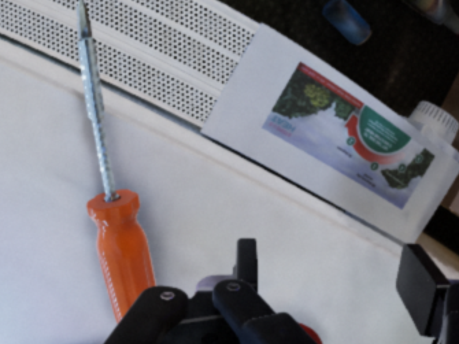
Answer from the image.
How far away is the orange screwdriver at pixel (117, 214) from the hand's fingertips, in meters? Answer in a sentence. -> The straight-line distance between the gripper tips and the orange screwdriver at pixel (117, 214) is 0.108 m.
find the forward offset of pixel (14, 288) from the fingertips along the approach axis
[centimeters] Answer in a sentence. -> Measured along the approach axis, the fingertips are short of pixel (14, 288) by 5.4 cm.
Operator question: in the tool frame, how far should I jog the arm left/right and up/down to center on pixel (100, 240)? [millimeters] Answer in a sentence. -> Aligning the claw with pixel (100, 240) in the gripper's frame takes 113 mm to the left and 15 mm down.
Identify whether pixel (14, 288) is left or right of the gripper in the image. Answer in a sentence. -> Relative to my fingers, pixel (14, 288) is on my left.
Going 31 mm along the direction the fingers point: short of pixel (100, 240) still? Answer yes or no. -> Yes.
